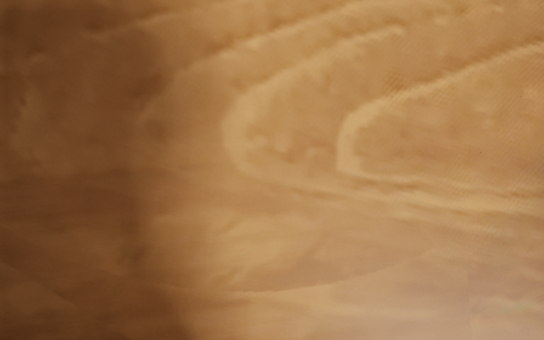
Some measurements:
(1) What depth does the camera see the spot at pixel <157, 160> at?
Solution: 11.1 cm.
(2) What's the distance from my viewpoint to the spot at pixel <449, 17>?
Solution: 11.3 cm.
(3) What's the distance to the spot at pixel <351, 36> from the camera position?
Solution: 11.2 cm.
